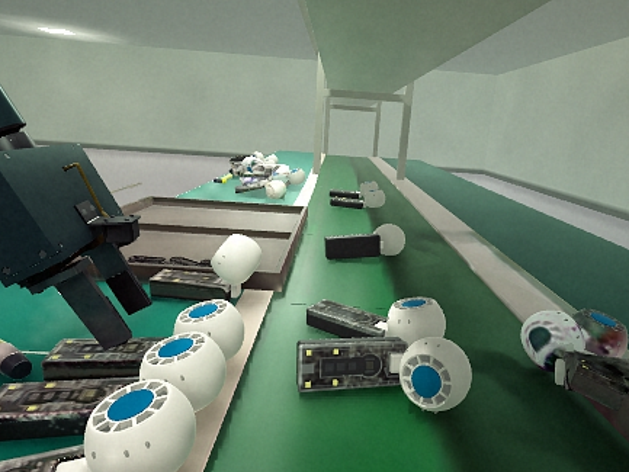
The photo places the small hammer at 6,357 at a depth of 411 mm.
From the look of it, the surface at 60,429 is 338 mm from the camera.
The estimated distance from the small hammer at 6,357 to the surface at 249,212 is 752 mm.
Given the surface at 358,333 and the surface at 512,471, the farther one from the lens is the surface at 358,333.
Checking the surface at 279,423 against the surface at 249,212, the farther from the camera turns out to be the surface at 249,212.
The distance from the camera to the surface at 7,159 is 322 mm.
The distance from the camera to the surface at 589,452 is 344 mm.
